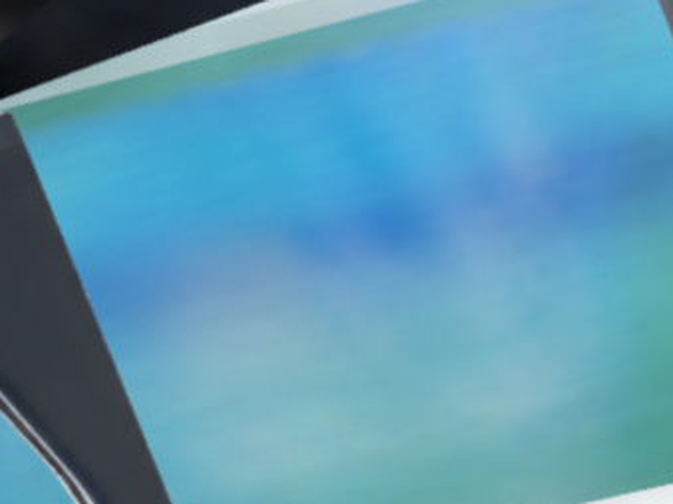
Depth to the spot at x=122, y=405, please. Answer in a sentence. The range from the camera to the spot at x=122, y=405 is 48.3 centimeters.
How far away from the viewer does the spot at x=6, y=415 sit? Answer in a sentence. In this image, the depth of the spot at x=6, y=415 is roughly 51.5 centimeters.
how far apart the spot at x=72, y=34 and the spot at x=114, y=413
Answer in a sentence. As the crow flies, the spot at x=72, y=34 to the spot at x=114, y=413 is 5.6 centimeters.
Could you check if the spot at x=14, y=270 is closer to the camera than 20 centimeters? No
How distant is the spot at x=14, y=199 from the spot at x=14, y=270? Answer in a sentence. Between the spot at x=14, y=270 and the spot at x=14, y=199, the distance is 0.8 centimeters.
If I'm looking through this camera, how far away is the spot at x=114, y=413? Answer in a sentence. The spot at x=114, y=413 has a depth from the camera of 48.3 centimeters.
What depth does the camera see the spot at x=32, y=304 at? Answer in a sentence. The depth of the spot at x=32, y=304 is 47.6 centimeters.
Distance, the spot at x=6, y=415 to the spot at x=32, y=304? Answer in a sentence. The estimated distance from the spot at x=32, y=304 to the spot at x=6, y=415 is 4.2 centimeters.
